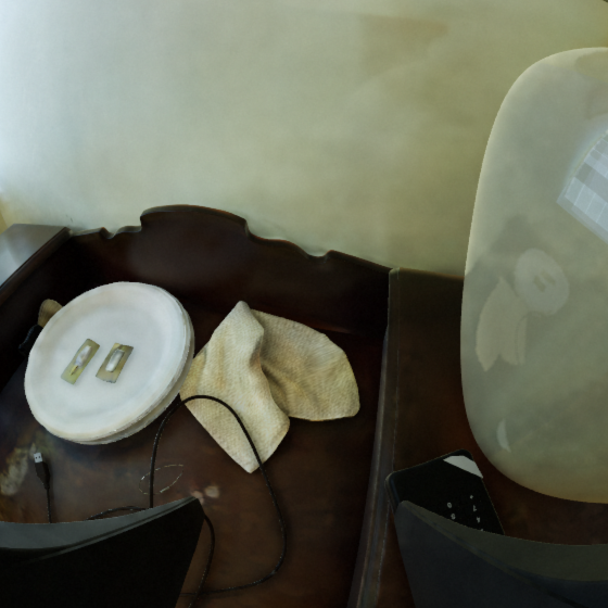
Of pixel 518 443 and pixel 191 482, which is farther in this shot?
pixel 191 482

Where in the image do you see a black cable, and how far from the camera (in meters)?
(157,438), 0.240 meters

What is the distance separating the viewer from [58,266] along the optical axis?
42.6 centimetres

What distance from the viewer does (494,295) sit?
10.5 centimetres

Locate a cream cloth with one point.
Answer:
(274,352)

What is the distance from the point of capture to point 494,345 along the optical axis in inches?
4.32

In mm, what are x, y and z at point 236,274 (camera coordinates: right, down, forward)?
(-87, -38, 399)

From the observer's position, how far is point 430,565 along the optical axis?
0.06 meters

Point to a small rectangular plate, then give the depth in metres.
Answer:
(117, 362), 0.351 metres

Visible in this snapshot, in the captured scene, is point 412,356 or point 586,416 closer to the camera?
point 586,416

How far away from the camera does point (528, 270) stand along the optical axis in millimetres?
81

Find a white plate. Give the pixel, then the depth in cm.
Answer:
[148,371], 34.9 cm

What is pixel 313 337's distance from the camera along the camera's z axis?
1.236ft

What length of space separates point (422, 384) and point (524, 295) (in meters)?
0.15

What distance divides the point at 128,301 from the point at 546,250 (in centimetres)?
49.3

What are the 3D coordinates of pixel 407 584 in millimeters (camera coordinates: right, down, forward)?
(56, 160, 124)

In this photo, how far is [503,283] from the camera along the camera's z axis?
97mm

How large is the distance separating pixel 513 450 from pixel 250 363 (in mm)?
270

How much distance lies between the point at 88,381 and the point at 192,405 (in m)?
0.15

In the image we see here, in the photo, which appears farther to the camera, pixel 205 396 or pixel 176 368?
pixel 176 368

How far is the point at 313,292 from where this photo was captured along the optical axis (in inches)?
15.22
